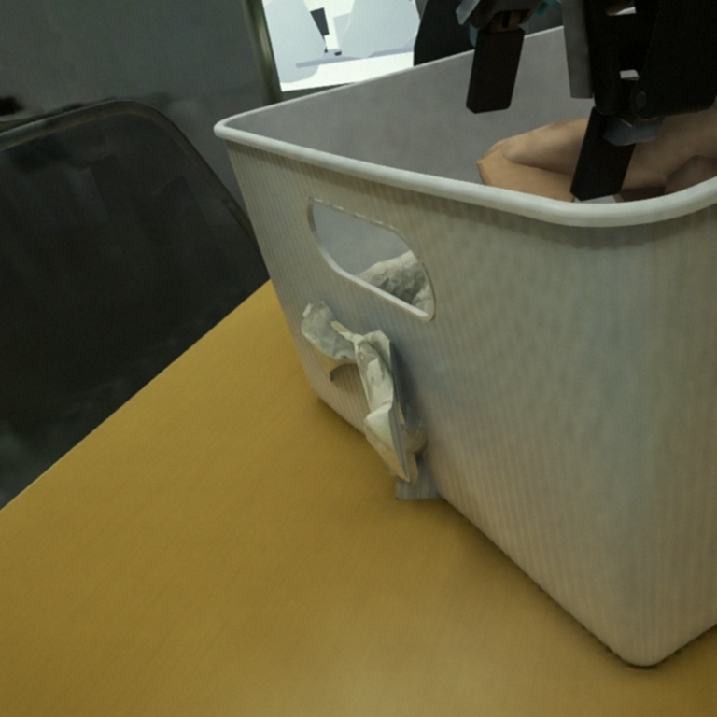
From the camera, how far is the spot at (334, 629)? 28.9 cm
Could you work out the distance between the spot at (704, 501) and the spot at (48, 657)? 24.9 cm
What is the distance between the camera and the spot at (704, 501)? 22.5 cm
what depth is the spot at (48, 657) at 30.3 cm
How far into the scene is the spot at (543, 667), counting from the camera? 25.7 cm
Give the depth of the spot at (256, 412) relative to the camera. 44.7 cm
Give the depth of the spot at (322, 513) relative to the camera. 35.3 cm
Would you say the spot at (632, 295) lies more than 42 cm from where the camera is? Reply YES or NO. NO
